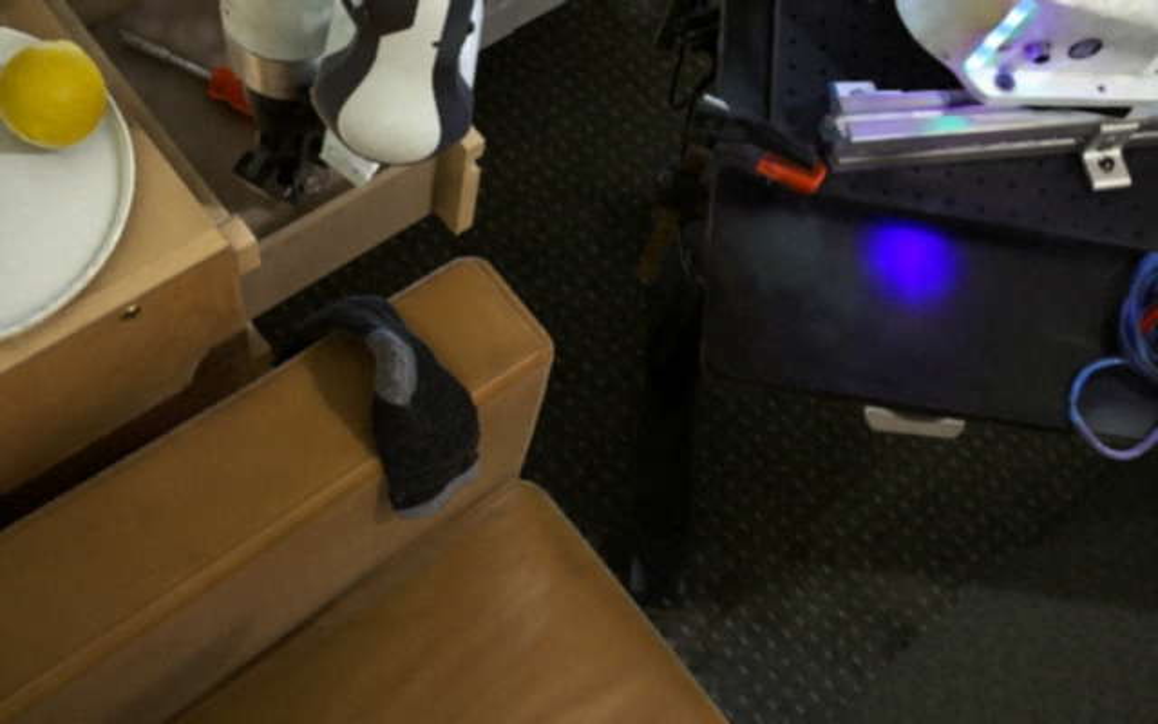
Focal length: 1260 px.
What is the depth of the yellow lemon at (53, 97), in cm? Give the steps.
Actual size ≈ 7.0 cm
Opposite edges: (53, 42), (53, 147)
Size in the image = 147 - 42 = 105 px
Distance from the camera = focal length * actual size / size in the image = 1260 * 7.0 / 105 = 84.0 cm
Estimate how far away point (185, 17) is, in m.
1.158
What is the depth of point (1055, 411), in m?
0.917
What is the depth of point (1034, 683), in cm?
161.6
